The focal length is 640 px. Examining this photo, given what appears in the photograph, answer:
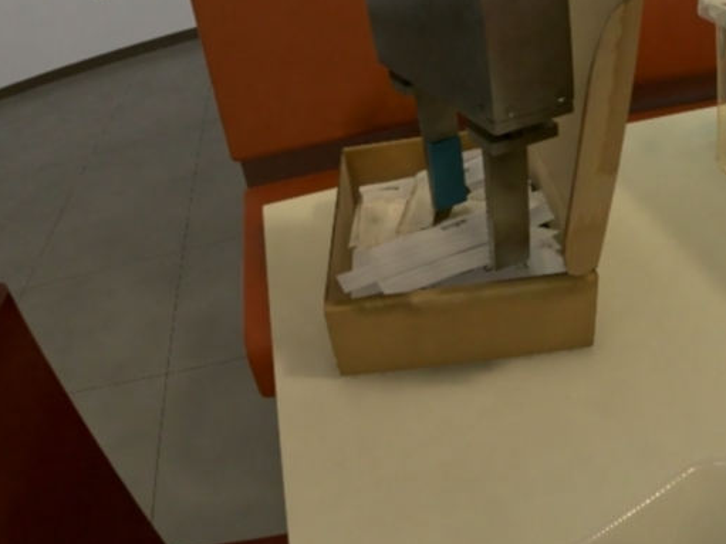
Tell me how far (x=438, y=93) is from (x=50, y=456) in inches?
10.64

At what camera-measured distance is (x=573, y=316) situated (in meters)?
0.333

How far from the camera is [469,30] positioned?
0.837 ft

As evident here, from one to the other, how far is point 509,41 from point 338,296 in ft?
0.622

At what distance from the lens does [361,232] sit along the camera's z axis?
437mm

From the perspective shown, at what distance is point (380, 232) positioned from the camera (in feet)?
1.435

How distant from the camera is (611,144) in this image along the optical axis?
273mm

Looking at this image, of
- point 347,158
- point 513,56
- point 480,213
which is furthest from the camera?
point 347,158

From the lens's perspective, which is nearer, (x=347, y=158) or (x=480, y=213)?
(x=480, y=213)

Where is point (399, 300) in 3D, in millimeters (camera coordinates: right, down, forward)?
(19, 15, 331)

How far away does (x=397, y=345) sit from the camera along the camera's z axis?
34.7 centimetres

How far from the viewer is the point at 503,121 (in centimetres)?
26.8

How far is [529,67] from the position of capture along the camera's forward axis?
258 mm

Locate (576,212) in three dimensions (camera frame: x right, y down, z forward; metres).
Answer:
(0.094, -0.026, 0.274)

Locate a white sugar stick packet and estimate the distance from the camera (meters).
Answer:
[478, 235], 0.390 meters

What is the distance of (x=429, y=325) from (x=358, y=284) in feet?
0.177

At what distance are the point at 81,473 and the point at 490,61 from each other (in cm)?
29.7

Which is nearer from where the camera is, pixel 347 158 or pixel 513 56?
pixel 513 56
